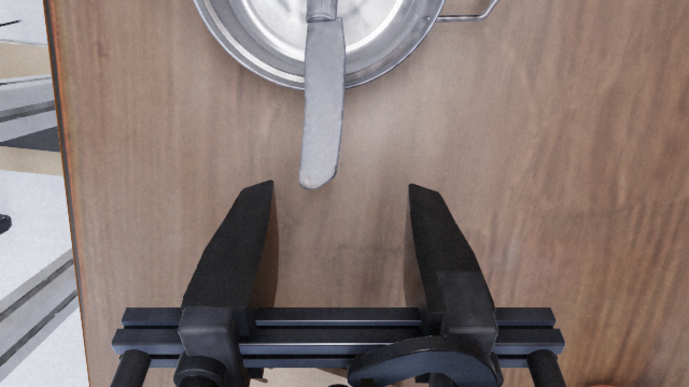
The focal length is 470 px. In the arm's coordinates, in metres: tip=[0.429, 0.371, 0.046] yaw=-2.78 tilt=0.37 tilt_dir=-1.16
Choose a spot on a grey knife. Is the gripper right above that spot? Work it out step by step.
Grey knife: pixel (318, 145)
Going straight down, the gripper lands at: (345, 148)
Gap right in the image ≈ -0.010 m
Gap up in the image ≈ 0.011 m
Image right, in the arm's axes = (cos(yaw), sin(yaw)) = (cos(-2.78), sin(-2.78)) = (-0.935, -0.354)
Image up, in the arm's axes = (-sin(yaw), cos(yaw)) = (0.354, -0.935)
Move = gap right × image right + gap up × image up = -0.010 × (-0.935, -0.354) + 0.011 × (0.354, -0.935) = (0.013, -0.007) m
Goal = tip + move = (0.429, 0.371) + (0.013, -0.007) = (0.442, 0.364) m
Length of the move = √(0.013² + (-0.007)²) = 0.015 m
Lined up (within 0.02 m)? 0.015 < 0.02, so yes
